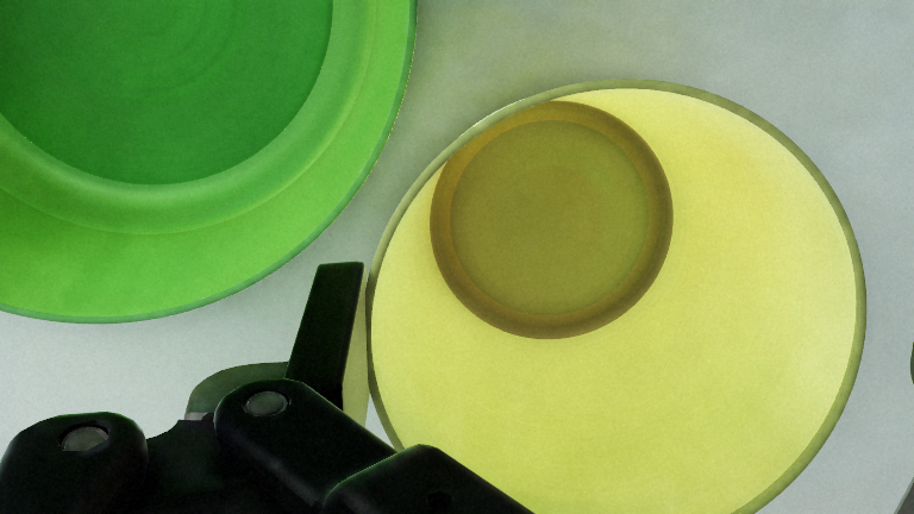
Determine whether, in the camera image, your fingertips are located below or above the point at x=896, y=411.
Above

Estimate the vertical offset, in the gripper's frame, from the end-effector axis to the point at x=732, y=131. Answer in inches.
Up 0.9 in

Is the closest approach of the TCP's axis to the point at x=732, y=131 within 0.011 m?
No

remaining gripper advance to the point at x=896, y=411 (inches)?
2.3 in

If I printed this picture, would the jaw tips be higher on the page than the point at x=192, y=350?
Yes

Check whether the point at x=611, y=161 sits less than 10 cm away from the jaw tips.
Yes

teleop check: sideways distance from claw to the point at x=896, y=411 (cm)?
Right 8.0 cm

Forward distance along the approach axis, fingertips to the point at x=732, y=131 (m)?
0.010 m

